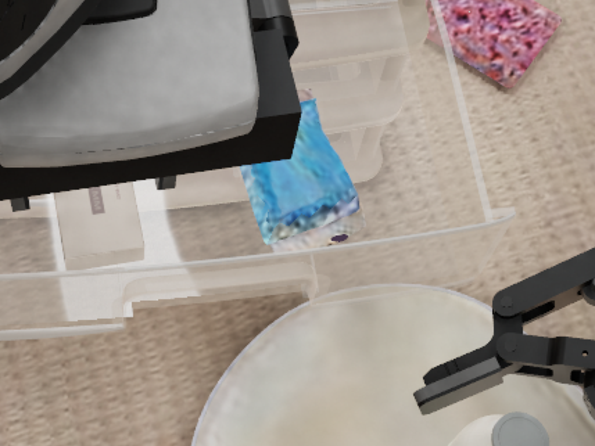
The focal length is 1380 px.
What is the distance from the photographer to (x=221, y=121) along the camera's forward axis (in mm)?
322

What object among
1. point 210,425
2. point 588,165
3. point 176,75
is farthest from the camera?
point 588,165

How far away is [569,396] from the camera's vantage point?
646 millimetres

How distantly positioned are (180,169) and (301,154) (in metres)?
0.179

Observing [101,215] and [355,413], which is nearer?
[101,215]

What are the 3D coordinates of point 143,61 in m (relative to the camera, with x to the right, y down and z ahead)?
(-0.035, -0.037, 0.316)

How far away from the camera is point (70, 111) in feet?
1.022

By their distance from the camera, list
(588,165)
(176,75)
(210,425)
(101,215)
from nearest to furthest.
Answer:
(176,75)
(101,215)
(210,425)
(588,165)

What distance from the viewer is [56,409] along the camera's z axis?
634 mm

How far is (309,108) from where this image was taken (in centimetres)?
54.6

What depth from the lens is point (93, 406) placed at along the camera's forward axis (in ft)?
2.088

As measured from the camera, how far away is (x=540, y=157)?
2.364ft

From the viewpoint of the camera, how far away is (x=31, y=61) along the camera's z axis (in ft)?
0.837

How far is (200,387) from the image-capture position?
2.122ft

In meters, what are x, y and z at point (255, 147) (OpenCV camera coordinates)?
(-0.011, -0.020, 0.357)

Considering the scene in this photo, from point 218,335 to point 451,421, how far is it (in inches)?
4.59

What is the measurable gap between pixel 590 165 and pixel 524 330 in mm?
103

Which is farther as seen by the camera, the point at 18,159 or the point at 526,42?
the point at 526,42

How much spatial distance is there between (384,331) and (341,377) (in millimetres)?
30

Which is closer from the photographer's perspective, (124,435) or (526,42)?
(124,435)

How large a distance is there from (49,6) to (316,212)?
28.7 cm

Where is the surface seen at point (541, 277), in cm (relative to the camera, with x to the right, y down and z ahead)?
(10.2, 2.3, 58.5)

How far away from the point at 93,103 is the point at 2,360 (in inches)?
13.88
